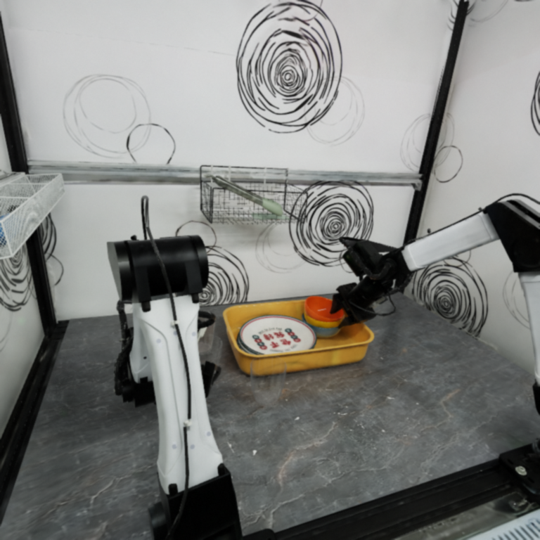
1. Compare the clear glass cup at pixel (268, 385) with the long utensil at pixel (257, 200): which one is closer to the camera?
clear glass cup
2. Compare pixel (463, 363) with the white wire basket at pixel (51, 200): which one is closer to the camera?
white wire basket at pixel (51, 200)
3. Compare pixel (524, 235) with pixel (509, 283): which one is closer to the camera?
pixel (524, 235)
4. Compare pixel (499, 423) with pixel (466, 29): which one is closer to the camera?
pixel (499, 423)
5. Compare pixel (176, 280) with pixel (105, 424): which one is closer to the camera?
pixel (176, 280)
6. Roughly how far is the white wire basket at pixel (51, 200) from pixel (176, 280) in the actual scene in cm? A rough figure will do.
53
